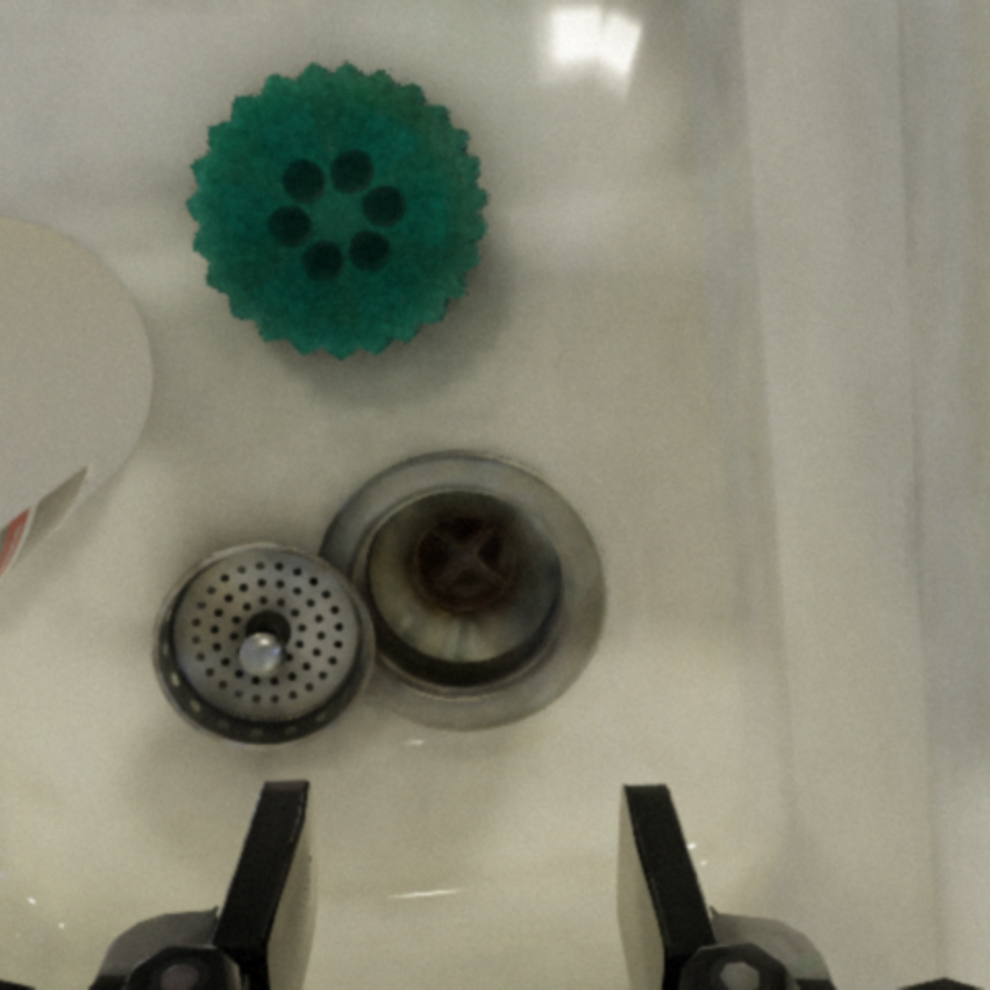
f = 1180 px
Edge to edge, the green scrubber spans 9.8 centimeters.
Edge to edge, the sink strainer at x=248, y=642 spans 8.2 centimeters.
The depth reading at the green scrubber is 40.1 centimeters.
